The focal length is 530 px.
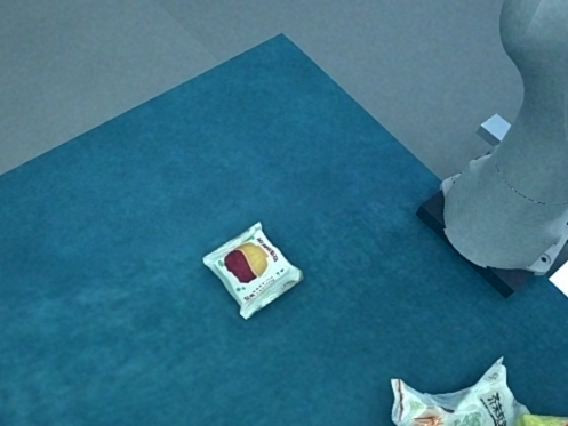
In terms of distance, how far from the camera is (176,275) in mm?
711

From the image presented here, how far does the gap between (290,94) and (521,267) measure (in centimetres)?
45.1

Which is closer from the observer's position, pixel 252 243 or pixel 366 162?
pixel 252 243

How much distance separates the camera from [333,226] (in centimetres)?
77.6

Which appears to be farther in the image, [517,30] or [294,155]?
[294,155]

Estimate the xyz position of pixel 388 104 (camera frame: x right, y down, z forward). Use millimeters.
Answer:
(377, -394, 1959)

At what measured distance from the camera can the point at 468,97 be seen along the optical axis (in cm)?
201.4

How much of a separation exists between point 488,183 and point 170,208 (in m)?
0.429

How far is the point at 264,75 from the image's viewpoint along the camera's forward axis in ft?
3.038

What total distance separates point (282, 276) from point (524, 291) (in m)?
0.338

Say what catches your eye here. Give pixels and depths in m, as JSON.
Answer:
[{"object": "white snack bag", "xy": [424, 418], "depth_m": 0.585}, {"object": "white square snack packet", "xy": [247, 268], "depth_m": 0.701}]

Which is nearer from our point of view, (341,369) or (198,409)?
(198,409)

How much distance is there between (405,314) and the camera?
2.338 ft

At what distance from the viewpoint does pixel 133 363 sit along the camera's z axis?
64.4 cm

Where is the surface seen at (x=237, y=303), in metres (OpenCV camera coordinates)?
(-0.062, 0.119, 0.699)

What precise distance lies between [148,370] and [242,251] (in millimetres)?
192

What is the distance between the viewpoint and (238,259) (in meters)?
0.702

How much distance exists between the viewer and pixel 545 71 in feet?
1.639
